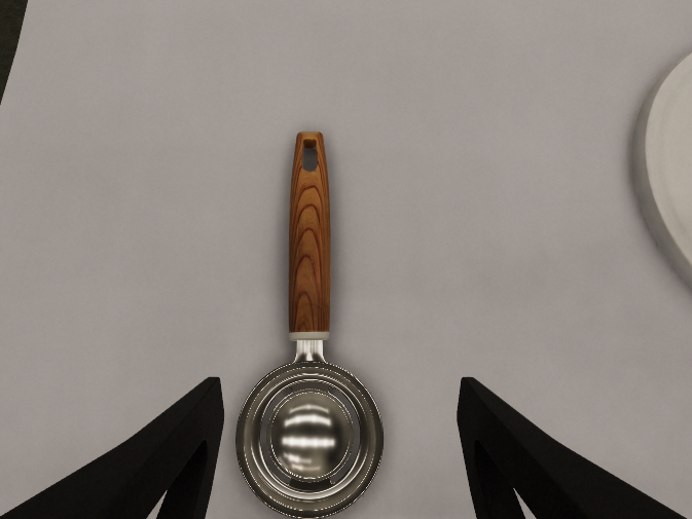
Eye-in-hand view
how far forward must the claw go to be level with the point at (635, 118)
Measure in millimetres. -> 205 mm
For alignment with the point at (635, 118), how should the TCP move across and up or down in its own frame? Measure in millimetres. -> right: 191 mm, up: 38 mm
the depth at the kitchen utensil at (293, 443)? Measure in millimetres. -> 233 mm
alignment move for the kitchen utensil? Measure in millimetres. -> left: 24 mm, down: 109 mm
